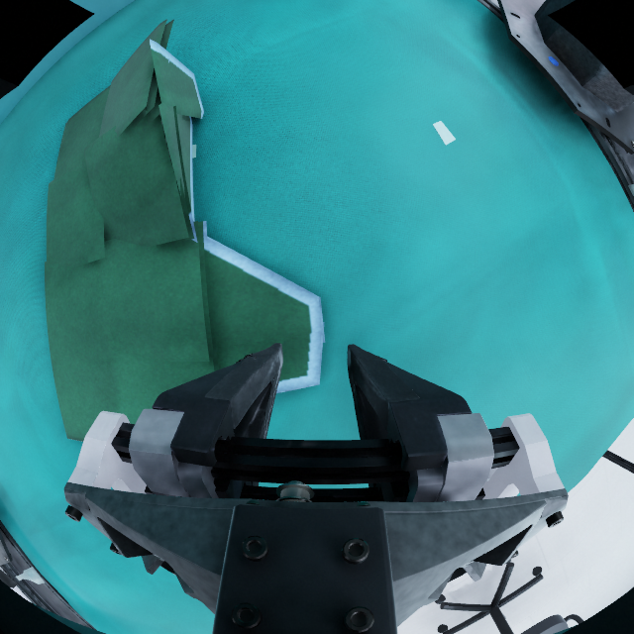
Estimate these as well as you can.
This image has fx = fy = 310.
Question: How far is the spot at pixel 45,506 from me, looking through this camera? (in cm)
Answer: 20.4 cm.

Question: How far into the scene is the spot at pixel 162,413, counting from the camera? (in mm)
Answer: 80 mm.

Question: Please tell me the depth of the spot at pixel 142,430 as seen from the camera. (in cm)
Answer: 7.3 cm.

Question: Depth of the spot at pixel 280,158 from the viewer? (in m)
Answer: 0.191 m.

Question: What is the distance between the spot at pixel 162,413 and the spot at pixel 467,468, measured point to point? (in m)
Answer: 0.086 m.

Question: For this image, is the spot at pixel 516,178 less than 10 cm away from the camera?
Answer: Nope.

